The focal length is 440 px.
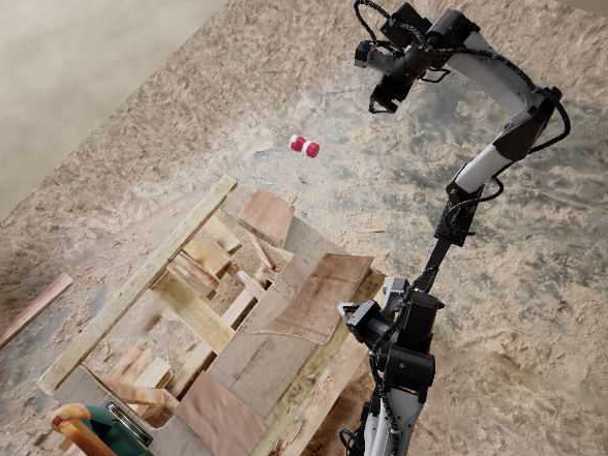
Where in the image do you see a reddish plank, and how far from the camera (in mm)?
(35, 307), 1932 mm

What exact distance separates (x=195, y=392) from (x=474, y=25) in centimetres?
97.2

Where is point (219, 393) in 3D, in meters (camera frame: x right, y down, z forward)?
(-0.198, 0.389, 1.018)

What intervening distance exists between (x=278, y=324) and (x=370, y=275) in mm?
307

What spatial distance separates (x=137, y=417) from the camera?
102.2cm

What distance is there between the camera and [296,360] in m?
1.043

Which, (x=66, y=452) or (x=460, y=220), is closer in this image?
(x=460, y=220)

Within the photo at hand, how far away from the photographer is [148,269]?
1188mm

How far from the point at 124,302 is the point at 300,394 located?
20.69 inches

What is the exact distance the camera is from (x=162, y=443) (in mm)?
990

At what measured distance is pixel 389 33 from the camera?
0.866m

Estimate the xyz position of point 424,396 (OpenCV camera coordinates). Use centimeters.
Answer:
(17.7, 24.8, 63.9)

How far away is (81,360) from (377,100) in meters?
0.969

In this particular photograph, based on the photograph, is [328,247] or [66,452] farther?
[66,452]

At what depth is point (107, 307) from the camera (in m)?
1.150

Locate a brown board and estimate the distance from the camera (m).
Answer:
(335, 273), 0.955 m

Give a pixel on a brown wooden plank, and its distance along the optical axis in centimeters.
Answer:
[239, 438], 96.9 centimeters

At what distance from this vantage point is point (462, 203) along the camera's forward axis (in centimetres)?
107.2

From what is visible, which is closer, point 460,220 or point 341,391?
point 460,220

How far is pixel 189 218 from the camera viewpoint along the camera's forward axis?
1.245 metres
